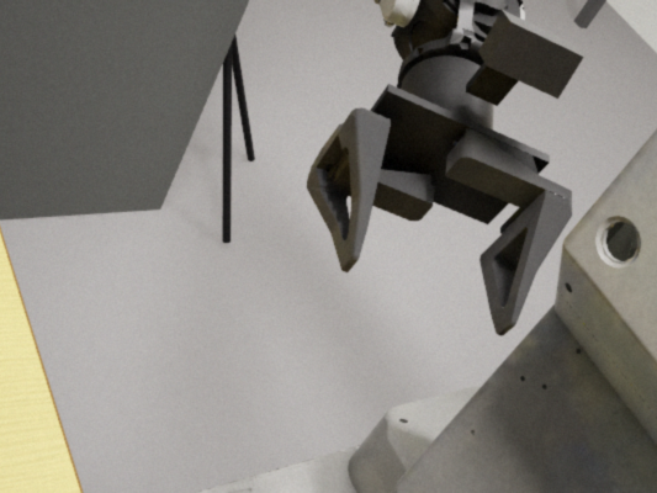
1. Looking at this photo, what's the depth of point <624, 424> in mm?
650 mm
2. whether point <399, 116> is farther from the viewer than point <512, 427>
Reply YES or NO.
NO
3. What's the distance from my viewpoint to point <645, 365> in mm?
576 mm
4. Need depth of point <452, 114> from the camera. (in mm)
504 mm
5. I want to know how far point <546, 77> is from the camera. (in mm)
459 mm
